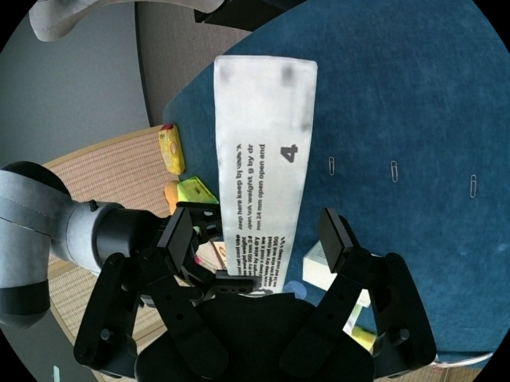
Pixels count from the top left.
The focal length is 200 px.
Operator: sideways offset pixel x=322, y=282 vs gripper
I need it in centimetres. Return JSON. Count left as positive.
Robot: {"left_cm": -11.0}
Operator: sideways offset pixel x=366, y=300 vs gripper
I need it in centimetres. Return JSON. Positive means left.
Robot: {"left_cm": -16.7}
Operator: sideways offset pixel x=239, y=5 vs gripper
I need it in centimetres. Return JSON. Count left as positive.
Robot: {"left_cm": 3.3}
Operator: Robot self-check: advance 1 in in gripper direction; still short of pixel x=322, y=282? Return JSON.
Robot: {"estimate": true}
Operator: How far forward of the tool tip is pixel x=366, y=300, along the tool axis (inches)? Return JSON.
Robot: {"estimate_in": 0.5}
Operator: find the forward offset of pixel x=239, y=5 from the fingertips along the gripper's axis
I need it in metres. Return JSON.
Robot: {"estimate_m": 0.352}
